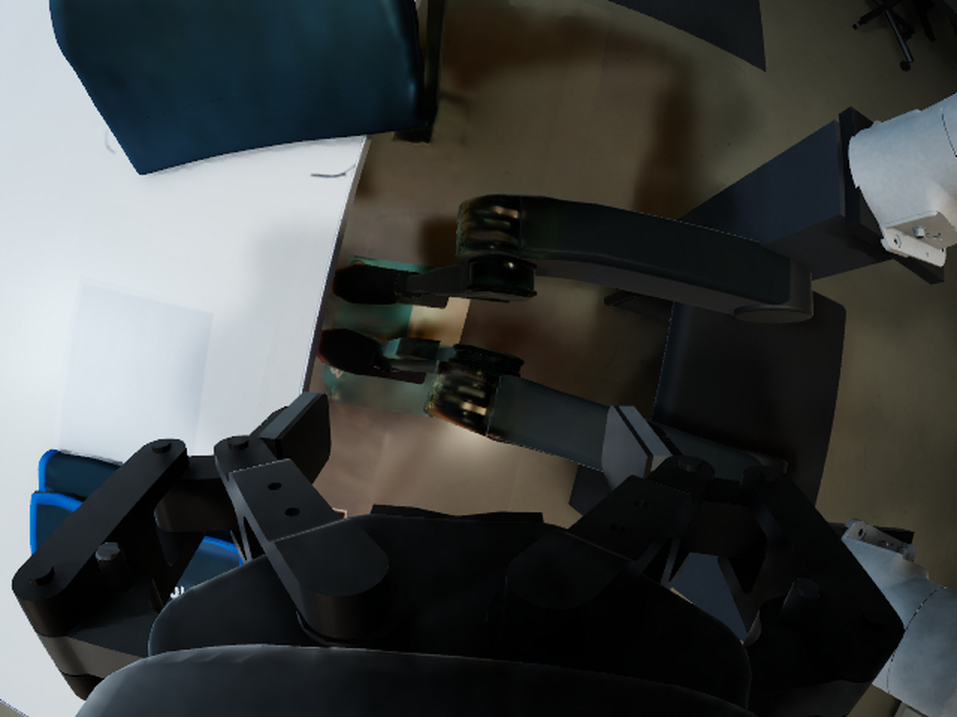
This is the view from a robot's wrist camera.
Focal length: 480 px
1. Distance from the end of the fingers to point (195,389), please. Measure in metres. Leave out the unit.
0.301
2. Distance from the end of the fingers to point (163,38), please. Measure in metres. Leave out the unit.
0.298
3. Distance from the end of the fingers to point (145,64), please. Measure in metres. Leave out the unit.
0.314
